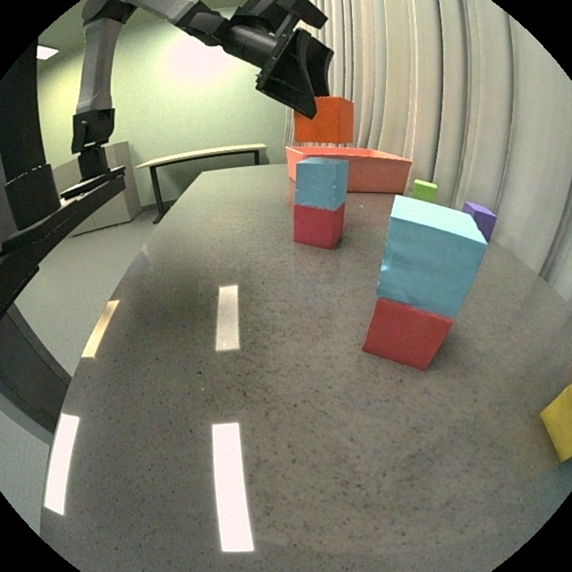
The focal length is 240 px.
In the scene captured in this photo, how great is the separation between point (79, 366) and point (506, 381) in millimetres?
417

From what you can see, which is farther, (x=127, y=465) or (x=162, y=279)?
(x=162, y=279)

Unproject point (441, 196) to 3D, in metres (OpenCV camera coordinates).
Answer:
(0.430, -0.249, 0.545)

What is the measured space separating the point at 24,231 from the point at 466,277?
14.26 inches

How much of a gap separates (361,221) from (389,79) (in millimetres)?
685

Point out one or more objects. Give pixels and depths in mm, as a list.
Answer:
- orange block [335, 113]: 228 mm
- blue block [430, 273]: 133 mm

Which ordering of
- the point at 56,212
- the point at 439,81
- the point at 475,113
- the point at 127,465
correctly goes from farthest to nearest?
the point at 439,81 → the point at 475,113 → the point at 56,212 → the point at 127,465

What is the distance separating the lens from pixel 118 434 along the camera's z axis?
5.04 inches

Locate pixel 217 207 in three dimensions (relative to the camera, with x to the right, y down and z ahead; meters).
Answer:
(-0.154, -0.176, 0.511)

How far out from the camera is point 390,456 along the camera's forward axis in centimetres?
12.2

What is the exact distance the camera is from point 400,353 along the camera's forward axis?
6.98 inches

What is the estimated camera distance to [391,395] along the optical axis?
0.526 feet

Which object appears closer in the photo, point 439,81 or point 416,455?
point 416,455

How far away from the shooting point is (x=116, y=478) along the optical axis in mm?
100

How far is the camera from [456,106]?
1.254ft

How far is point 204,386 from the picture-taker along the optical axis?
171 mm

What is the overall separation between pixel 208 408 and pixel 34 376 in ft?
1.572

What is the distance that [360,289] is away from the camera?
0.266 meters
